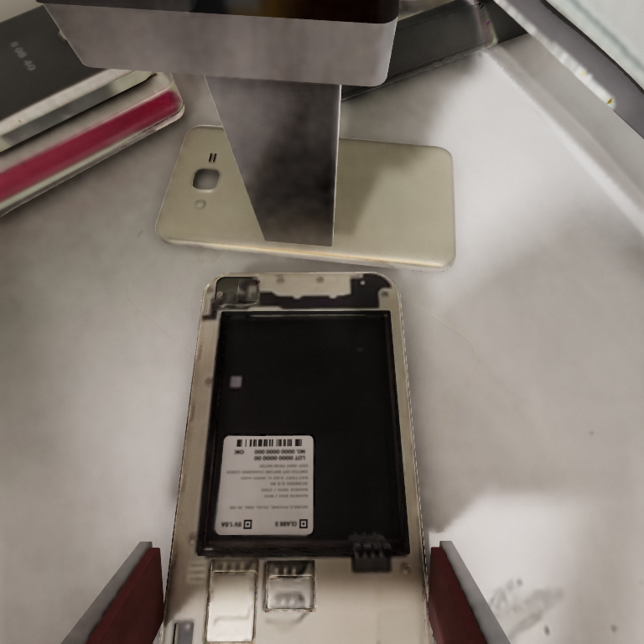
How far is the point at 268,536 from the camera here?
0.321 feet

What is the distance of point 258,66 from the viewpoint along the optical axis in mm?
35

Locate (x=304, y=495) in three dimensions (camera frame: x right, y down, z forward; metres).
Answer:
(-0.006, 0.057, 0.102)

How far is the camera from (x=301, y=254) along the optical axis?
15.0 centimetres

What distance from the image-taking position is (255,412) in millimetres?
110

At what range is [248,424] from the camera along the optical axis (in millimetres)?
109

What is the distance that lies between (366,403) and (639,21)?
0.557 feet

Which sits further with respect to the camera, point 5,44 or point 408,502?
point 5,44

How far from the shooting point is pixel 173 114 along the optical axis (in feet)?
0.565

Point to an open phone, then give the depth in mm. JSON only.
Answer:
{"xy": [271, 375], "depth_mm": 114}

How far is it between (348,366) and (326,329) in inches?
0.65

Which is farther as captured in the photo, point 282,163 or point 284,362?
point 284,362

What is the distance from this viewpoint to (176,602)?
0.089 metres

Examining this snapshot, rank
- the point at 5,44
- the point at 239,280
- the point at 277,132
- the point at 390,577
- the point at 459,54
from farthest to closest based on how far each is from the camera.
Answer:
1. the point at 459,54
2. the point at 5,44
3. the point at 239,280
4. the point at 390,577
5. the point at 277,132

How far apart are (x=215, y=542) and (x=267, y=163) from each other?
113mm

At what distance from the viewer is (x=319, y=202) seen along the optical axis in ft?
0.286

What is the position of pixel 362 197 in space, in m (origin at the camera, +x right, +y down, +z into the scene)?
(0.021, -0.064, 0.159)

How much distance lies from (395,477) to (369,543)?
0.069 ft
